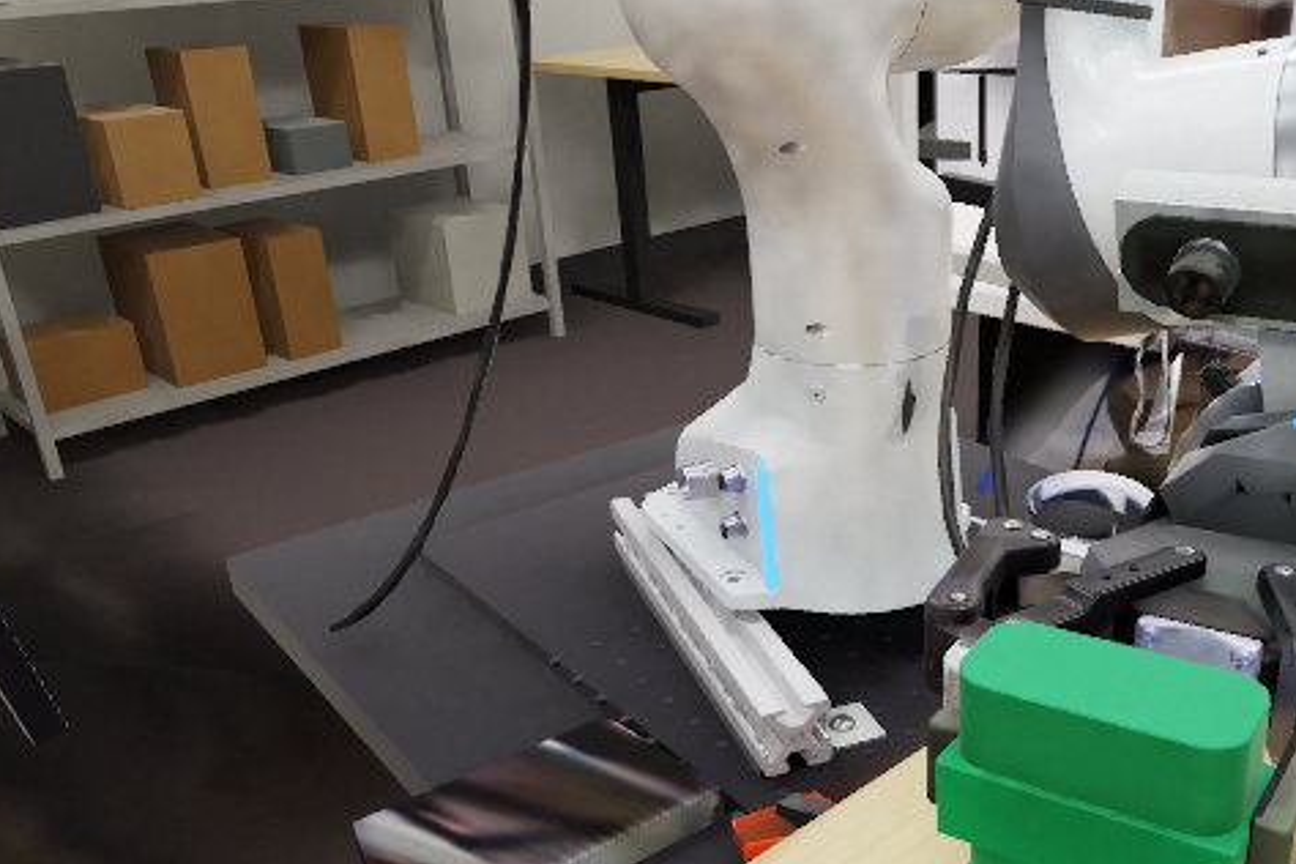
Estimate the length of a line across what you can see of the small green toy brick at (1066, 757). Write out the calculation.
Real span ≈ 5.9 cm
Edge pixels: (960, 728), (1254, 808)
Span in pixels = √((1254 − 960)² + (808 − 728)²) = 305 px
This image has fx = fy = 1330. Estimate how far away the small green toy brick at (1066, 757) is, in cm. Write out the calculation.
Distance = focal length × real span ÷ span in pixels = 1330 × 5.9 ÷ 305 = 25.7 cm
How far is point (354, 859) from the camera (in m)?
1.778
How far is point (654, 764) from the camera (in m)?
0.708
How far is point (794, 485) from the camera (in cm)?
73.1
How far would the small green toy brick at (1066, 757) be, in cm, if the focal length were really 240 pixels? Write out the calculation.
Distance = focal length × real span ÷ span in pixels = 240 × 5.9 ÷ 305 = 4.6 cm
